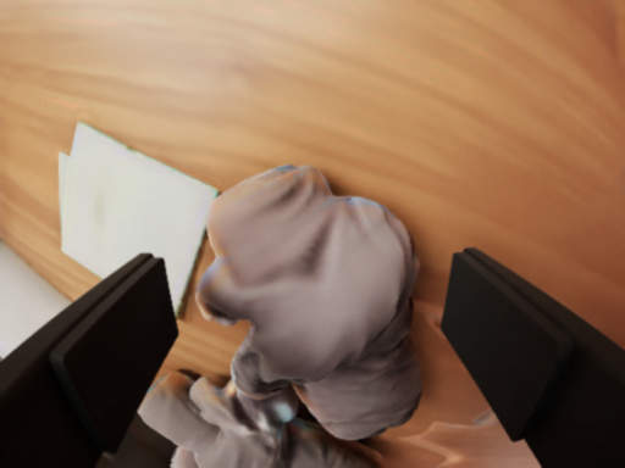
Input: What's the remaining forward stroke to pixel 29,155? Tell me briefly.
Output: 4.7 centimetres along the approach axis.
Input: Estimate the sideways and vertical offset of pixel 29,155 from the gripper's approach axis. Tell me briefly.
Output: You'd move 12.9 centimetres to the left and 4.1 centimetres up.
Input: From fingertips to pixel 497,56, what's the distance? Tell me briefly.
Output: Distance is 8.2 centimetres.
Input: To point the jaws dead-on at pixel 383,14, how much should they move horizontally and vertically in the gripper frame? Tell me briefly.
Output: It's 2.0 centimetres to the right and 7.2 centimetres up.
